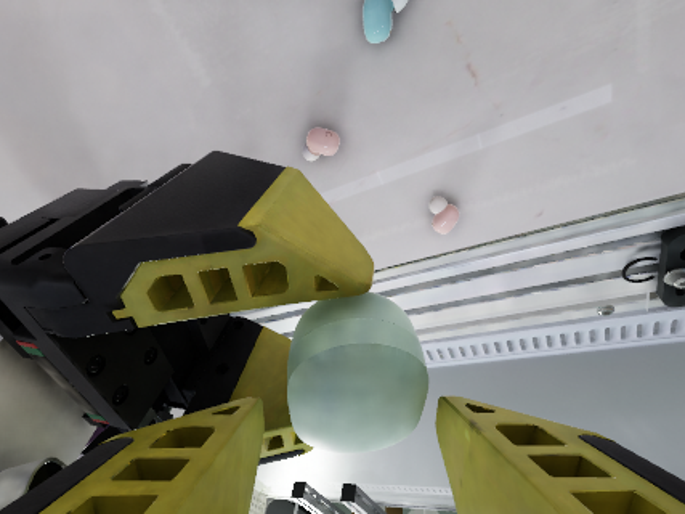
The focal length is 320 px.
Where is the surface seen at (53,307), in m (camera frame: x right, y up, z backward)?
(-0.065, -0.011, -0.071)

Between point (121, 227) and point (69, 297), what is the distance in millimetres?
20

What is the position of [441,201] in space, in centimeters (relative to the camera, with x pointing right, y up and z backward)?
(6.8, 3.8, -22.2)

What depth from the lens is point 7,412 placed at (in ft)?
0.290

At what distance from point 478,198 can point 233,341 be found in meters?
0.183

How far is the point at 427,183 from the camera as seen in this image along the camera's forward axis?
8.88 inches

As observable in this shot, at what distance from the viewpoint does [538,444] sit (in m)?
0.075

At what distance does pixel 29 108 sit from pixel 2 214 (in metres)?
0.149

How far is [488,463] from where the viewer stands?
68 millimetres

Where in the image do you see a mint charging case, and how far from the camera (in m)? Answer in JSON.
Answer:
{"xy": [334, 379], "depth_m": 0.082}

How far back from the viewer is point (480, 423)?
76 mm

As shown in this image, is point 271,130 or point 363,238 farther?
point 363,238

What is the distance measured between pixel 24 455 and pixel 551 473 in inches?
5.50

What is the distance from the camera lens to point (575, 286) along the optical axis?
262mm

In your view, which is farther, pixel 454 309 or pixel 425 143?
pixel 454 309

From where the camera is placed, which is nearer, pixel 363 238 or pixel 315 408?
pixel 315 408

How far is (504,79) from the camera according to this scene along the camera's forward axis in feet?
0.591

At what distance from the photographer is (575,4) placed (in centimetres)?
15.7

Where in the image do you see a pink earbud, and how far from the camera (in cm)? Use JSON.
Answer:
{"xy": [313, 150], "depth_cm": 20.9}
